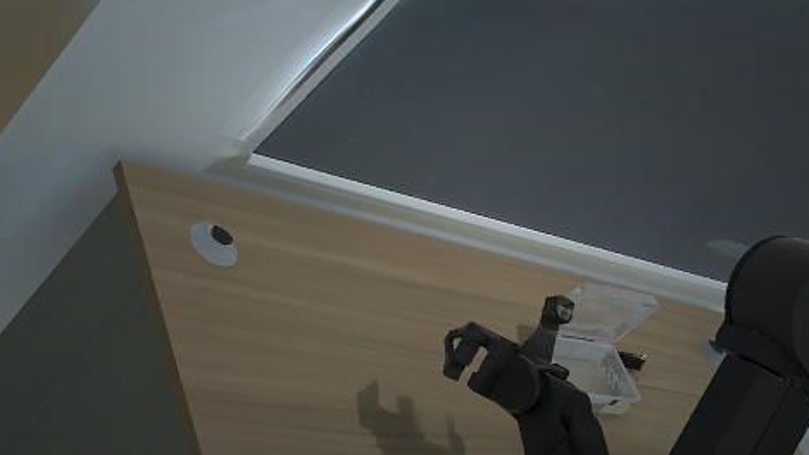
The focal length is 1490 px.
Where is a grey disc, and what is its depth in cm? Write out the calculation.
Position in the image: (218, 243)
Endpoints: (191, 232), (235, 254)
Span in pixels = sqrt((235 - 191)^2 + (254 - 232)^2) = 49 px
Real span: about 6.0 cm
Depth = focal length * real span / span in pixels = 1490 * 6.0 / 49 = 182.4 cm
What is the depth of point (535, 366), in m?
1.61
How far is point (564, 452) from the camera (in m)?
1.49
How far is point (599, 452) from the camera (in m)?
1.50
